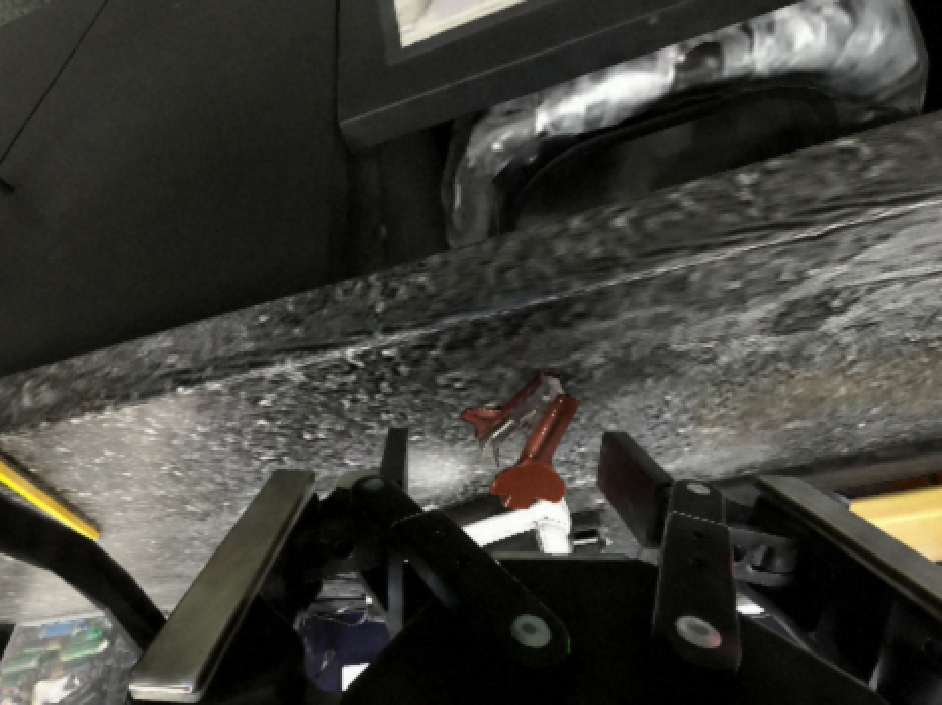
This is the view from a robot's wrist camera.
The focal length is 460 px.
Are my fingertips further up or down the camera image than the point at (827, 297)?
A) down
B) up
A

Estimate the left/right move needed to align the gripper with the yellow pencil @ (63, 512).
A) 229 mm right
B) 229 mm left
B

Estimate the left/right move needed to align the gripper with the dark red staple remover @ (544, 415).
19 mm right

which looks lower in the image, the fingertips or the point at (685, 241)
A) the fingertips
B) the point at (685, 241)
A

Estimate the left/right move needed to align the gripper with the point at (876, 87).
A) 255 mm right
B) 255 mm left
A

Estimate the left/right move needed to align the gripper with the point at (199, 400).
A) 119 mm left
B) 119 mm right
A

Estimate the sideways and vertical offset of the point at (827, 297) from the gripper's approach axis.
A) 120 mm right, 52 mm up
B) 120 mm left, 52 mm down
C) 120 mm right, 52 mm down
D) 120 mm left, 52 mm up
A

